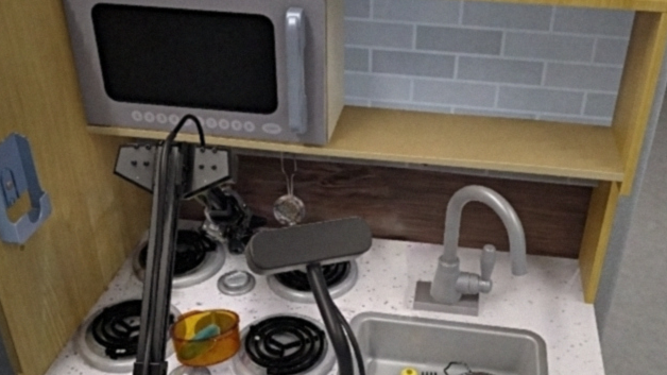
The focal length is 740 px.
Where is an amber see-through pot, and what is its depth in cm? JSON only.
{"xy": [209, 347], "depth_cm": 88.6}
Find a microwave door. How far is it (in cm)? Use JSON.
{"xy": [234, 82], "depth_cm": 90.2}
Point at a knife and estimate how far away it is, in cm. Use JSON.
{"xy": [409, 374], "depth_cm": 100.7}
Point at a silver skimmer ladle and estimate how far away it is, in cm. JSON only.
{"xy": [298, 203], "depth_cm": 109.6}
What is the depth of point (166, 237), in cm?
69.0
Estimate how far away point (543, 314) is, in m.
1.031
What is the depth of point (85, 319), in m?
1.000
